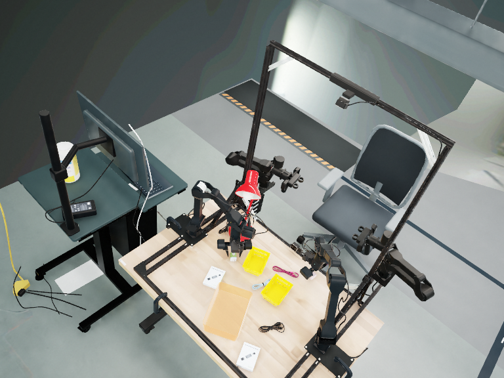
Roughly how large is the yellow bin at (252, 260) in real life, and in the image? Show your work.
True span ≈ 15.1 cm
Opposite edges: (250, 273), (261, 249)
Span in the image = √((261 − 250)² + (273 − 249)²) = 26 px
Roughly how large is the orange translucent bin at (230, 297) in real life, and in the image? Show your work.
True span ≈ 26.1 cm
Opposite edges: (218, 335), (235, 286)
Span in the image = √((235 − 218)² + (335 − 286)²) = 52 px
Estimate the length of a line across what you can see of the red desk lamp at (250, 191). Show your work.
True span ≈ 12.3 cm
Opposite edges: (240, 186), (261, 197)
Span in the image = √((261 − 240)² + (197 − 186)²) = 24 px
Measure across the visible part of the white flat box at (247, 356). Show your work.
True span ≈ 11.5 cm
Opposite edges: (243, 368), (252, 345)
Span in the image = √((252 − 243)² + (368 − 345)²) = 25 px
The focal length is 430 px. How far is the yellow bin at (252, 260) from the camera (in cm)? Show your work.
Depth = focal length × true span / span in the image = 430 × 15.1 / 26 = 249.7 cm
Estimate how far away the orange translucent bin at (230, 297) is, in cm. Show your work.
Depth = focal length × true span / span in the image = 430 × 26.1 / 52 = 215.8 cm
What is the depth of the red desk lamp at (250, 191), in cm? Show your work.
Depth = focal length × true span / span in the image = 430 × 12.3 / 24 = 220.4 cm
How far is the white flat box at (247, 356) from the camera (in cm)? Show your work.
Depth = focal length × true span / span in the image = 430 × 11.5 / 25 = 197.8 cm
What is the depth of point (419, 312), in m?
3.267
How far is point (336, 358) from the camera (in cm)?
201.6
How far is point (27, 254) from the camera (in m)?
3.123
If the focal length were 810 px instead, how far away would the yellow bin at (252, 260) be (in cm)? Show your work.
Depth = focal length × true span / span in the image = 810 × 15.1 / 26 = 470.4 cm
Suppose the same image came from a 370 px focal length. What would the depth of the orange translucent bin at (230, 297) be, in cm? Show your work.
Depth = focal length × true span / span in the image = 370 × 26.1 / 52 = 185.7 cm
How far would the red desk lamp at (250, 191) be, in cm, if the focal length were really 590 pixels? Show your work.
Depth = focal length × true span / span in the image = 590 × 12.3 / 24 = 302.4 cm
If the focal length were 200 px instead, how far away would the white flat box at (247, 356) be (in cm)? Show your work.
Depth = focal length × true span / span in the image = 200 × 11.5 / 25 = 92.0 cm
